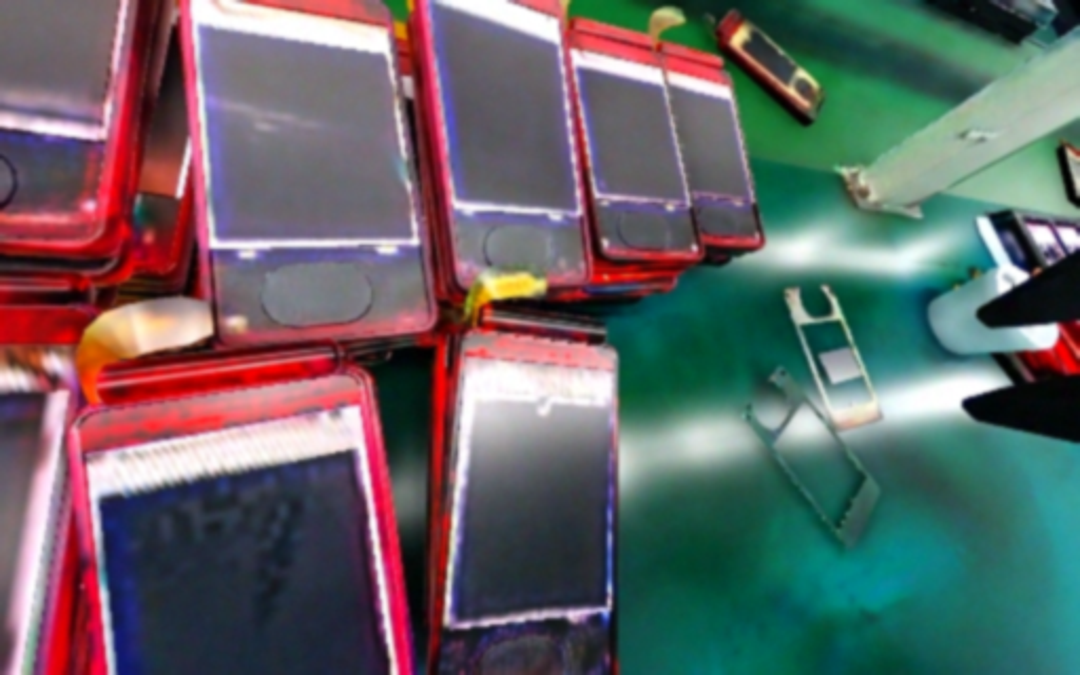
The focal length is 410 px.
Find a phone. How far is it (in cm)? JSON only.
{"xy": [515, 589], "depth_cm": 11.2}
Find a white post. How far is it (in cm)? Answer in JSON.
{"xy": [939, 152], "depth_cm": 30.4}
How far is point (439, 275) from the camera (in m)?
0.149
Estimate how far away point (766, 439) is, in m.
0.231
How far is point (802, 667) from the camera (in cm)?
20.0
